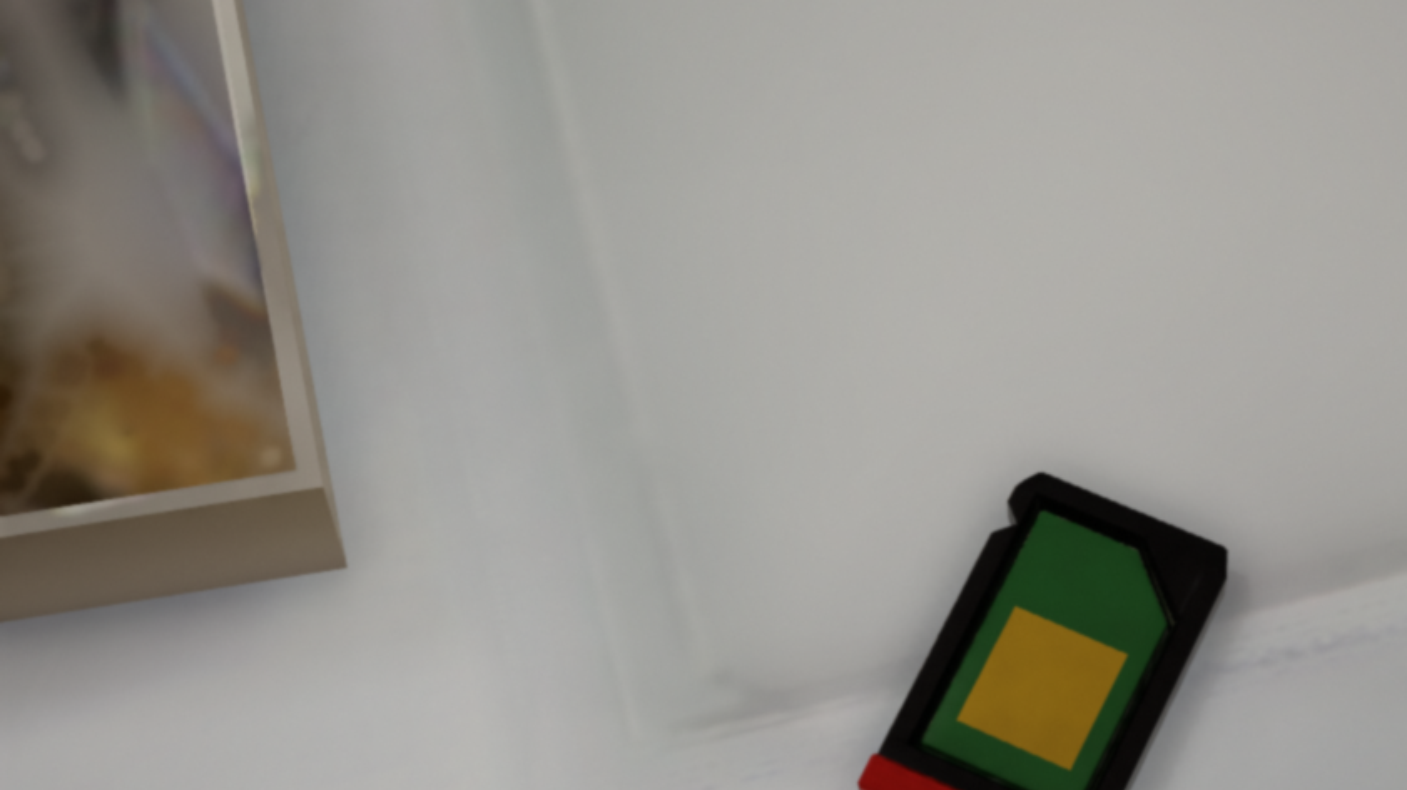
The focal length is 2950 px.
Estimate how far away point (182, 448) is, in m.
0.276
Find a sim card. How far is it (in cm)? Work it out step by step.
Location: (1051, 630)
Endpoints: (998, 779), (1116, 541)
Apparent span = √((1116 - 998)² + (779 - 541)²) = 266 px
True span ≈ 2.5 cm
Distance = focal length · true span / apparent span = 2950 · 2.5 / 266 = 27.7 cm
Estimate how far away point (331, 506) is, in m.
0.264
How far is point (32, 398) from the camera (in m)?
0.279
